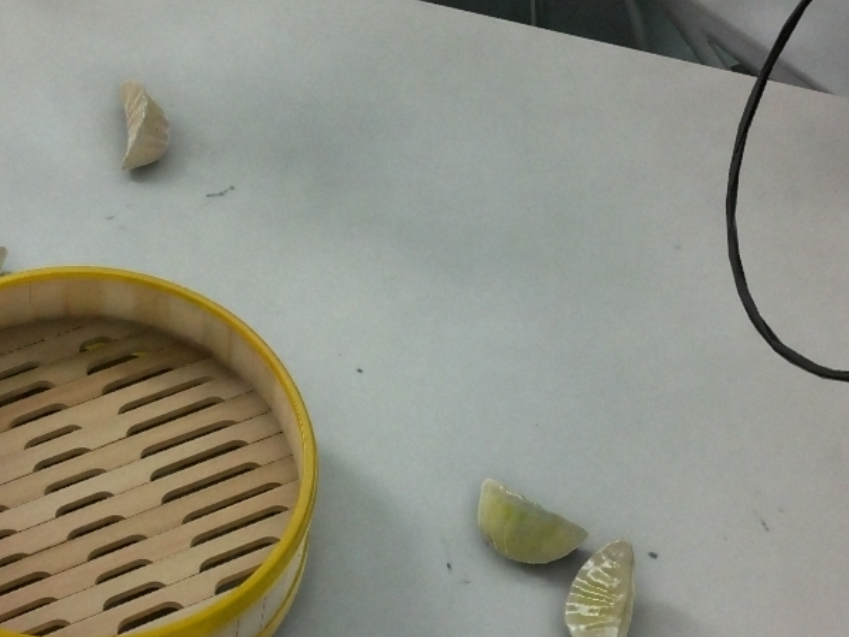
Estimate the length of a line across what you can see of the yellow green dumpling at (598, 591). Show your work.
True span: about 3.1 cm
Edges: (570, 587), (633, 598)
Apparent span = sqrt((633 - 570)^2 + (598 - 587)^2) = 64 px
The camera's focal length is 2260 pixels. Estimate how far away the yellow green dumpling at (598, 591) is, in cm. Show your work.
Depth = focal length * true span / apparent span = 2260 * 3.1 / 64 = 109.5 cm
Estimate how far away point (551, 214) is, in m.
1.233
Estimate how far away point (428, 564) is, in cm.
109.4
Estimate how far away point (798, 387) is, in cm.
117.2
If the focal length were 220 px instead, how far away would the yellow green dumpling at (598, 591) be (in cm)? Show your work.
Depth = focal length * true span / apparent span = 220 * 3.1 / 64 = 10.7 cm
